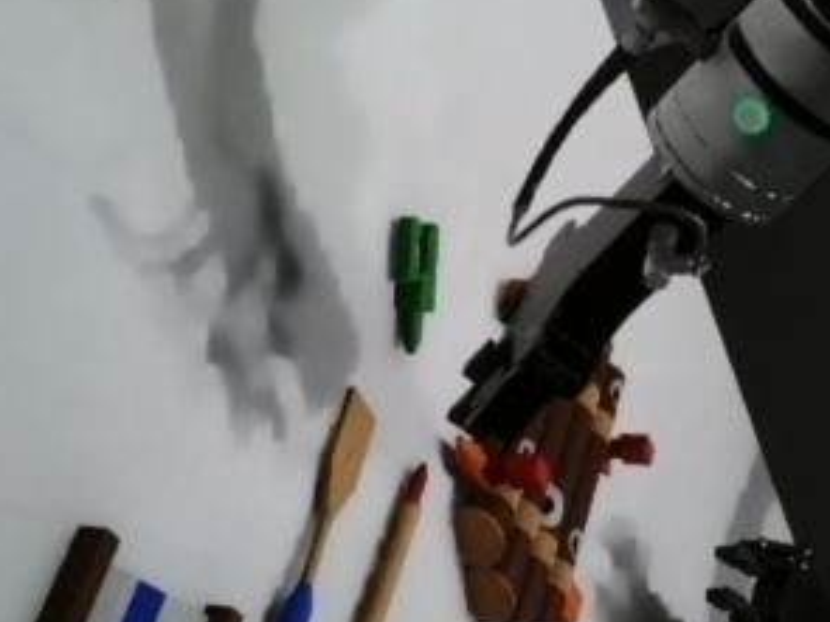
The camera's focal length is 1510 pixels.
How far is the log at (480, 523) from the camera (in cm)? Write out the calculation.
Actual span ~ 4.2 cm
Endpoints: (469, 562), (493, 484)
Span in pixels = sqrt((493 - 469)**2 + (562 - 484)**2) = 82 px
Distance = focal length * actual span / span in pixels = 1510 * 4.2 / 82 = 77.3 cm
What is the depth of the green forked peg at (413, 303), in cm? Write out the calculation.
Actual span ~ 6.2 cm
Endpoints: (410, 354), (419, 222)
Span in pixels = sqrt((419 - 410)**2 + (354 - 222)**2) = 132 px
Distance = focal length * actual span / span in pixels = 1510 * 6.2 / 132 = 70.9 cm
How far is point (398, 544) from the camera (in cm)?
70.0
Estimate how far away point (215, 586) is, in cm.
58.8
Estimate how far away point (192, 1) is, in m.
0.581
